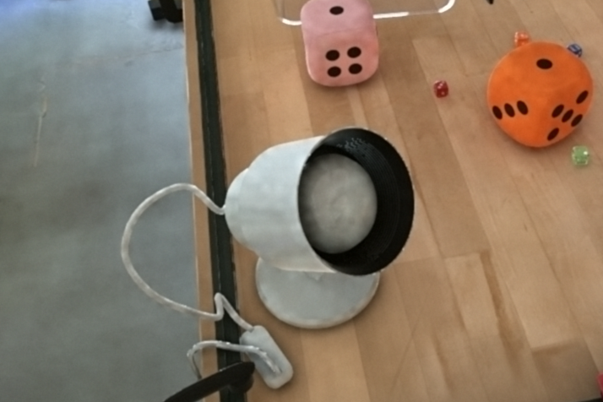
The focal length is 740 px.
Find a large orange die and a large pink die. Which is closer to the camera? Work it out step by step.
Large orange die: at (556, 91), depth: about 72.3 cm
Large pink die: at (346, 42), depth: about 80.9 cm
Depths: 72.3 < 80.9
Closer: large orange die
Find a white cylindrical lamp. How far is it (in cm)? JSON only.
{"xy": [346, 220], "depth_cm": 56.0}
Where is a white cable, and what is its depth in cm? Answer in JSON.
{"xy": [274, 365], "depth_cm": 59.2}
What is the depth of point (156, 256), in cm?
162.7
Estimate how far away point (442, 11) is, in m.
0.946
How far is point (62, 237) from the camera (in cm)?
167.7
